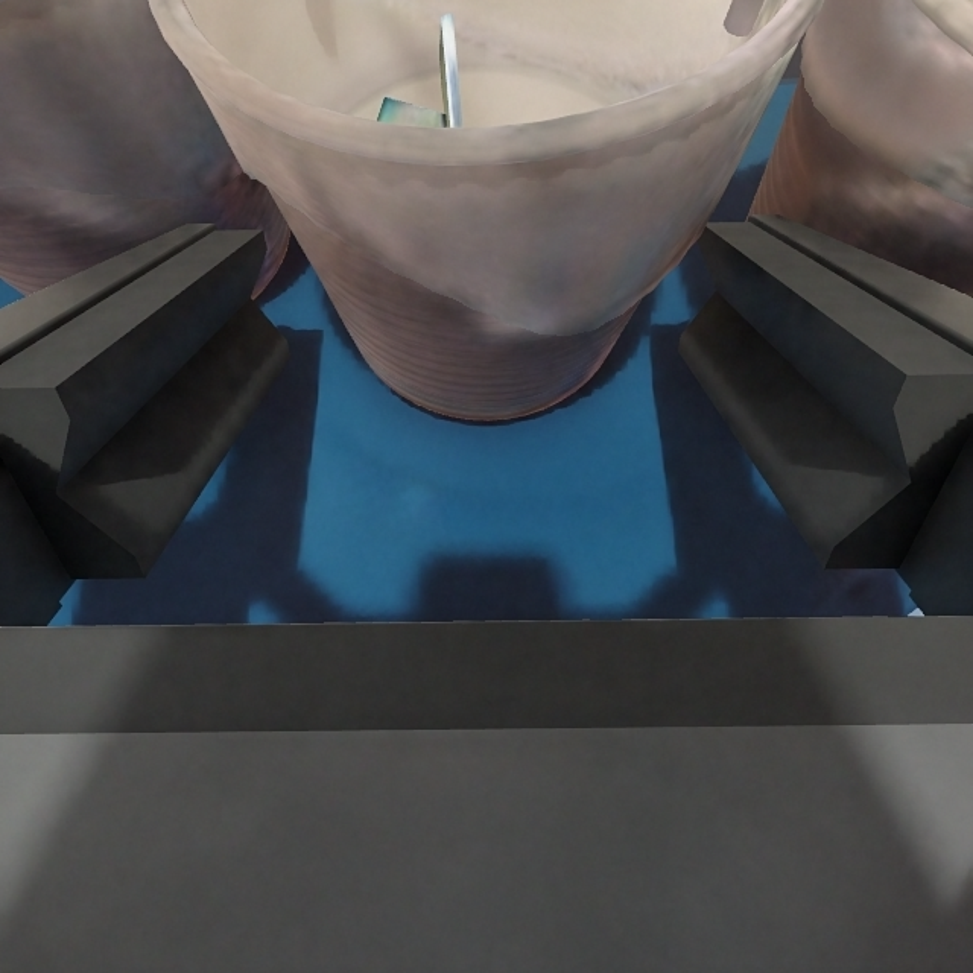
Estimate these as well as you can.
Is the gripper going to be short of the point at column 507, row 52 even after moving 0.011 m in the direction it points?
Yes.

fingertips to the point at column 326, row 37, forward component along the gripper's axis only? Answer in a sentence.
Counting only the direction the gripper points, the point at column 326, row 37 is ahead of the jaw tips by 0.012 m.

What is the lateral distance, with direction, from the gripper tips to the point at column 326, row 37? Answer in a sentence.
For the fingers to line up with the point at column 326, row 37, the hand should shift 0.025 m left.

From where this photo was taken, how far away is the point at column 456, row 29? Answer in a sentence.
The z-distance from the camera to the point at column 456, row 29 is 0.105 m.

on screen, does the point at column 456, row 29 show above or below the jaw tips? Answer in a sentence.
The point at column 456, row 29 appears above the jaw tips in the picture.

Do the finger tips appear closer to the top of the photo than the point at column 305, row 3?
No.

